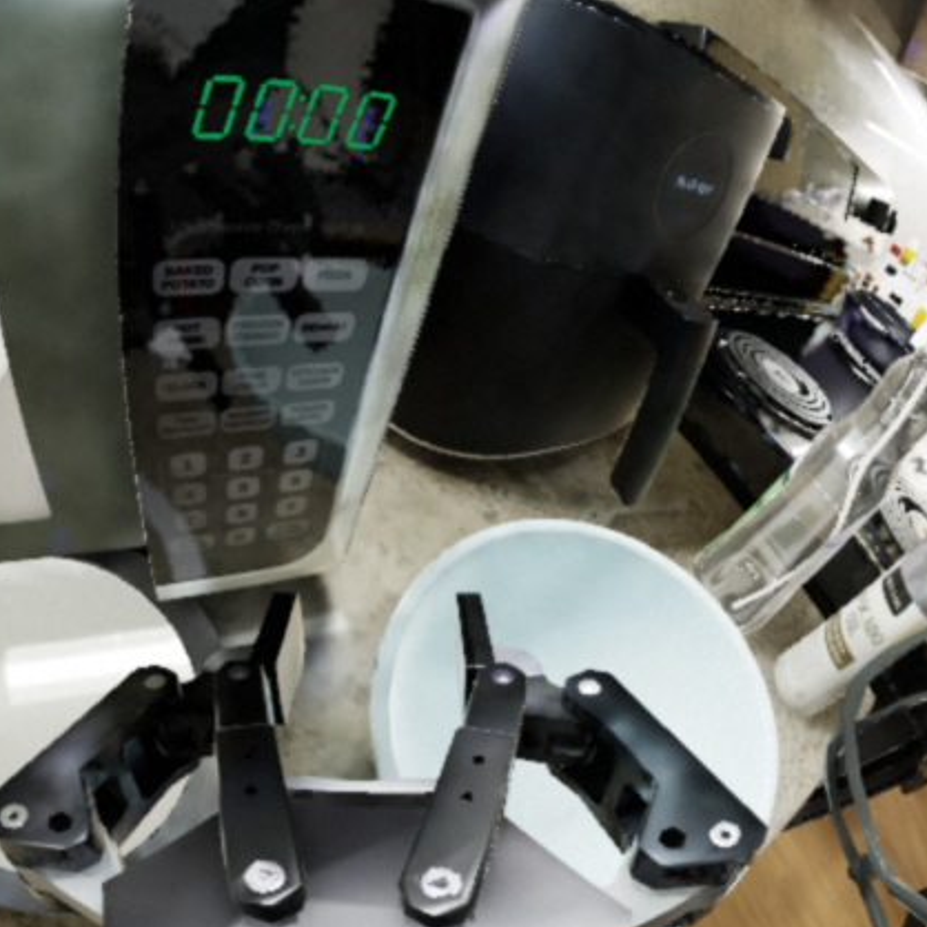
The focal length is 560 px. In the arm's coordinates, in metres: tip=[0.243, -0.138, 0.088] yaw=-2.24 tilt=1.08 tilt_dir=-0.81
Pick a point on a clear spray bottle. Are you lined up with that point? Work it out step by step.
Clear spray bottle: at (759, 573)
Spot straight below the gripper: (328, 714)
Offset right in the picture ~ 0.244 m
Offset up in the picture ~ 0.067 m
Picture right, in the arm's axes = (cos(yaw), sin(yaw)) = (cos(-2.24), sin(-2.24)) = (-0.620, -0.784)
Picture up, in the arm's axes = (-sin(yaw), cos(yaw)) = (0.784, -0.620)
Move = offset right * picture right + offset up * picture up = 0.244 * (-0.620, -0.784) + 0.067 * (0.784, -0.620) = (-0.099, -0.233) m
Target = tip + move = (0.243, -0.138) + (-0.099, -0.233) = (0.144, -0.371) m
Distance to move = sqrt((-0.099)**2 + (-0.233)**2) = 0.253 m
Lined up (within 0.02 m)? 0.253 >= 0.02, so no
